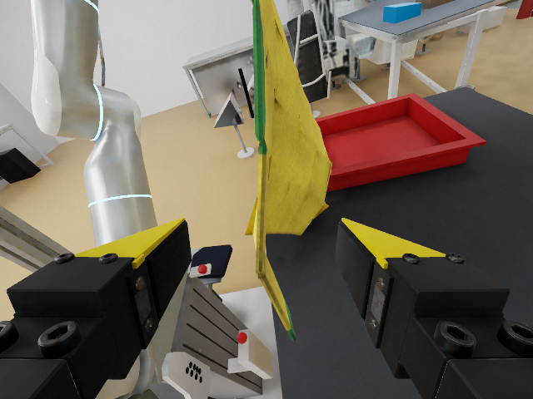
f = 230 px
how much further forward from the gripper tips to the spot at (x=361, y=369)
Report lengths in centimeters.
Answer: 12.8 cm.
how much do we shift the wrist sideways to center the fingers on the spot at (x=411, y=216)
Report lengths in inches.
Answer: Right 11.1 in.
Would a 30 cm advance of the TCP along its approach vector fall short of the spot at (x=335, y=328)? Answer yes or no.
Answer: No.
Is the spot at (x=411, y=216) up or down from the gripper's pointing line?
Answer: Down.
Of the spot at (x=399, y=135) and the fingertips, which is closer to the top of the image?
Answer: The spot at (x=399, y=135).
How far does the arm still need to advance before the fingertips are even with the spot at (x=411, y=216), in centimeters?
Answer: 32.1 cm.
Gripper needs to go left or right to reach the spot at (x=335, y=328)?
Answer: Right.
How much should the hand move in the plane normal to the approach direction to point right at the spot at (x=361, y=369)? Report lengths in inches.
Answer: Right 5.0 in, down 10.1 in.
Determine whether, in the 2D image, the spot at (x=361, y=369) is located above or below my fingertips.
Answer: Below.
